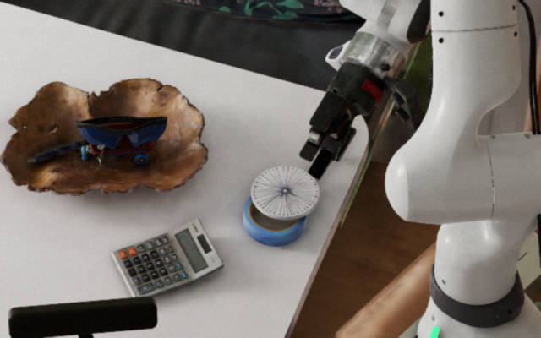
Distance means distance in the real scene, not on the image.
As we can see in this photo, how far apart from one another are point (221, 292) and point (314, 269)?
0.147m

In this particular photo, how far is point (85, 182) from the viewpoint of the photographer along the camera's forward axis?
3250mm

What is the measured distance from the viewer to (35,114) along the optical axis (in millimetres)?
3315

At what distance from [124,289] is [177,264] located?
0.277ft

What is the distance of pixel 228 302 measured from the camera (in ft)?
10.309

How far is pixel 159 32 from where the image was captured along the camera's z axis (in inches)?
149.84

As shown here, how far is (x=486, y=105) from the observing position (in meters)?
2.729

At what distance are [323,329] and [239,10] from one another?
2.126ft

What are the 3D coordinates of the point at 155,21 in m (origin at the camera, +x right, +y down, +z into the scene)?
(-0.204, -0.261, 3.824)

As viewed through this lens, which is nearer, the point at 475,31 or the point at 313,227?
the point at 475,31

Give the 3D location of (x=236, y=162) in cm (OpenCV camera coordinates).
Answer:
(-5.3, -1.0, 332.3)

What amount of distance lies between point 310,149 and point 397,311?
0.280 meters

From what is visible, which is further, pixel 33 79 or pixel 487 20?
pixel 33 79

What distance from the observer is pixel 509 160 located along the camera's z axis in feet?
8.991

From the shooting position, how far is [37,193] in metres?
3.272

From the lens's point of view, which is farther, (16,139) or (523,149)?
(16,139)

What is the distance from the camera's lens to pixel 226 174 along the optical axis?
3306 millimetres
